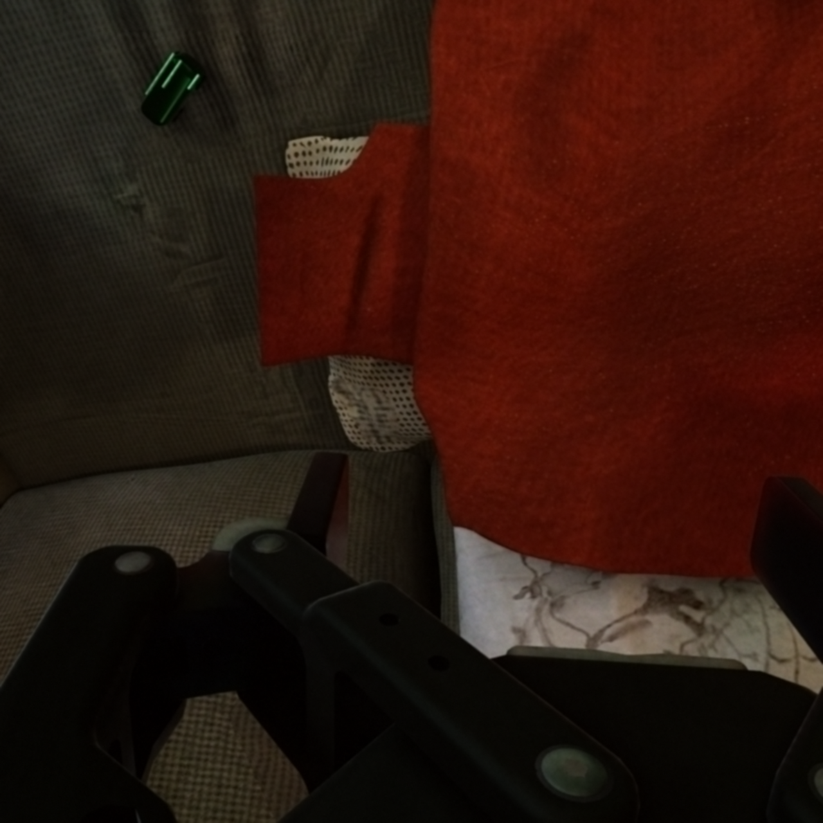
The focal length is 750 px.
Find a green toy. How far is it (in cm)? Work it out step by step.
Pixel: (182, 76)
Endpoints: (151, 121), (194, 59)
Span in the image = sqrt((194 - 151)^2 + (121 - 59)^2) = 75 px
True span: about 5.9 cm
Distance from the camera = focal length * true span / span in the image = 750 * 5.9 / 75 = 59.0 cm
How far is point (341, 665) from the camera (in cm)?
8.6
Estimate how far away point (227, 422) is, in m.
0.79
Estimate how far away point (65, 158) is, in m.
0.65
